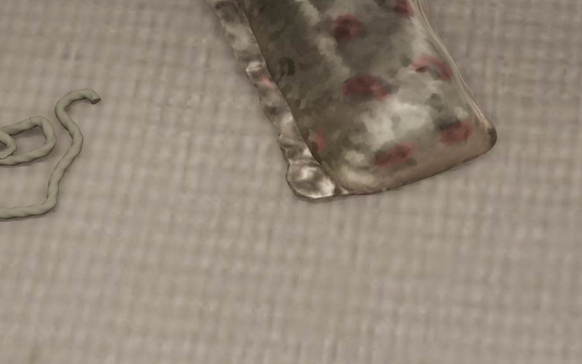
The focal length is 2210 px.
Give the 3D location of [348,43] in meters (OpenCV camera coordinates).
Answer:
(0.027, -0.065, 1.038)

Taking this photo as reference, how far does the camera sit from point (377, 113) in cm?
102.0

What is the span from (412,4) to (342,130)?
75 millimetres

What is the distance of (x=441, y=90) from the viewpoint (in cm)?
102.3

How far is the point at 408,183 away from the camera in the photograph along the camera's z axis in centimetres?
103.5

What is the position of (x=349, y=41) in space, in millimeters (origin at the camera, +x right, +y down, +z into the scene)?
(28, -66, 1038)

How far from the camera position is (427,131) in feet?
3.347

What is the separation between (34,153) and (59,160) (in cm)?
1.2

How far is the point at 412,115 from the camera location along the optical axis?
1.016 m

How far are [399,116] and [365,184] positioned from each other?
1.44 inches

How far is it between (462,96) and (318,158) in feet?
0.240

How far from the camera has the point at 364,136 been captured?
1.022 m

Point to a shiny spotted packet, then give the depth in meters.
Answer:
(279,1), 1.063 meters

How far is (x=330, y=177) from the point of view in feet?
3.382

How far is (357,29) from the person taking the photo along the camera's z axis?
1039 millimetres
